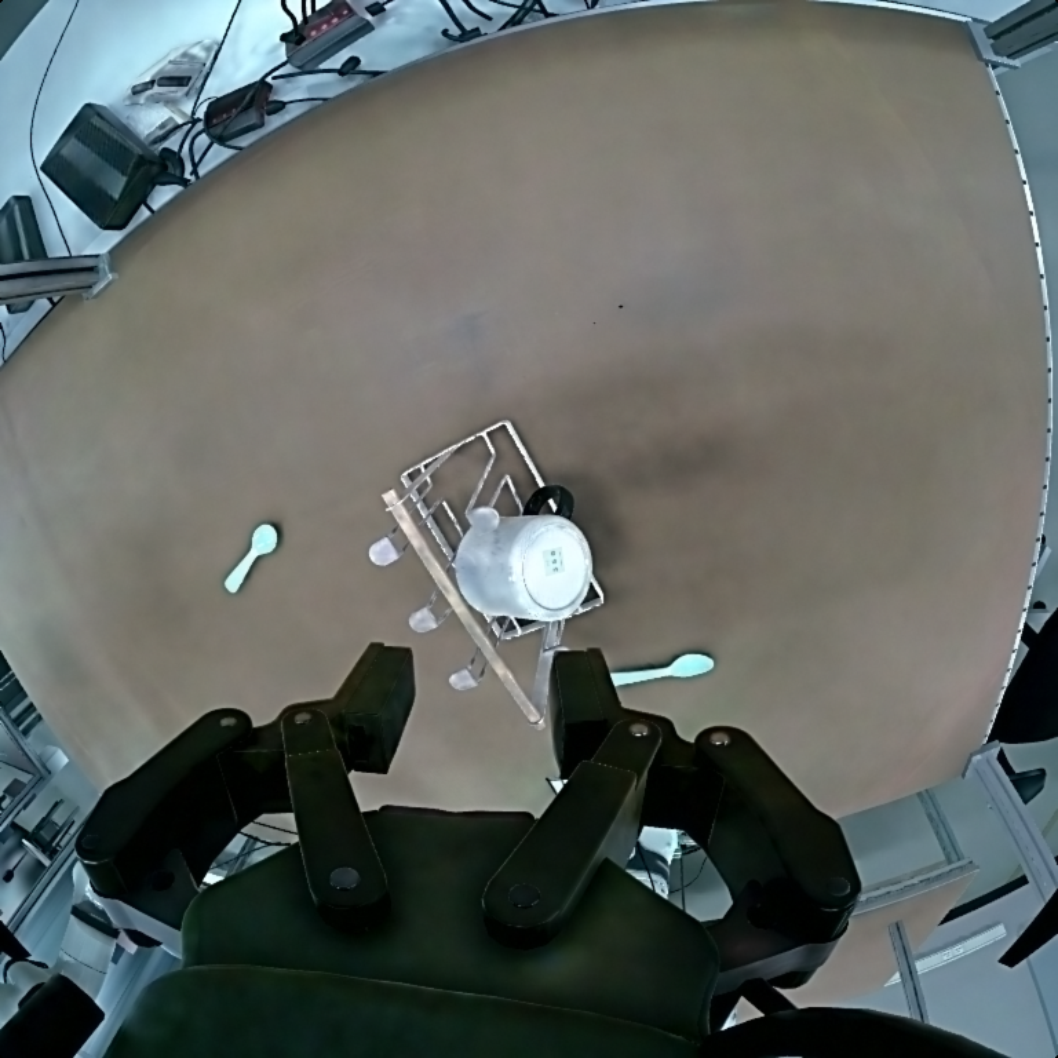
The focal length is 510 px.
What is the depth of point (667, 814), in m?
0.104
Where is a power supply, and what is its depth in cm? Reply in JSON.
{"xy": [102, 163], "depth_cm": 38.8}
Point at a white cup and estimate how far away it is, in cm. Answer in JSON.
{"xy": [543, 554], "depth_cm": 40.8}
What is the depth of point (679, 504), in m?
0.521
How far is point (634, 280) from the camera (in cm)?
43.8
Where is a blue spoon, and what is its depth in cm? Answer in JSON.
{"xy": [693, 666], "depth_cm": 59.4}
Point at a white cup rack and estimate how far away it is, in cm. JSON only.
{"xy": [491, 521], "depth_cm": 38.1}
